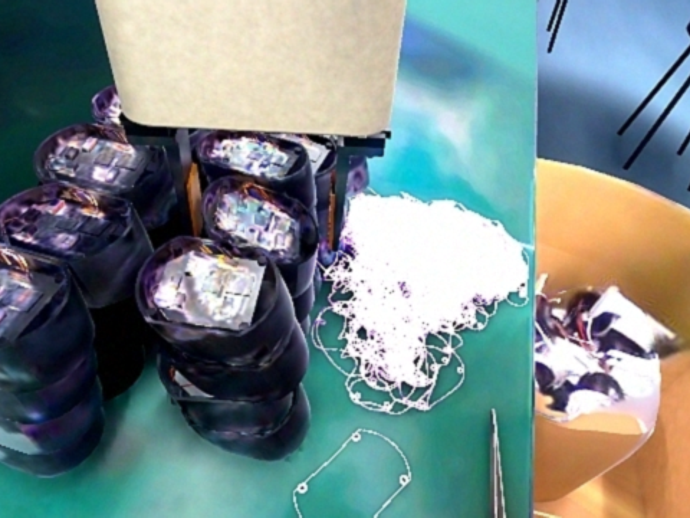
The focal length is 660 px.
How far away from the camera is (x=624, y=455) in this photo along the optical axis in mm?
1280

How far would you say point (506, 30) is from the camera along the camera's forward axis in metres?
1.104

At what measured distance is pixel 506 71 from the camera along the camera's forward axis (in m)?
0.992

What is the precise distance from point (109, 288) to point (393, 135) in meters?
0.477

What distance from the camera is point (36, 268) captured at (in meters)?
0.376

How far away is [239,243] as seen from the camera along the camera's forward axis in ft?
1.362

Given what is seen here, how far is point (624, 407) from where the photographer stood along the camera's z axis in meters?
1.259

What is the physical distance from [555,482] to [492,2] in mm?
965

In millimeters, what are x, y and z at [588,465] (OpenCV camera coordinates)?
(486, 411, 1293)

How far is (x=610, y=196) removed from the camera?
1.405 m

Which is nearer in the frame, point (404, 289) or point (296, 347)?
point (296, 347)

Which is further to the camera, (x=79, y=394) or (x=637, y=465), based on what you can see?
(x=637, y=465)

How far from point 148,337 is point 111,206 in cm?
12.9

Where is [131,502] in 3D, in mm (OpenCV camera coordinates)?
(-134, 153, 420)

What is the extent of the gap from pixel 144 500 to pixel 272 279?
6.31 inches

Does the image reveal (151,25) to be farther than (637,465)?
No

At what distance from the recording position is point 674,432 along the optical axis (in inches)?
58.77
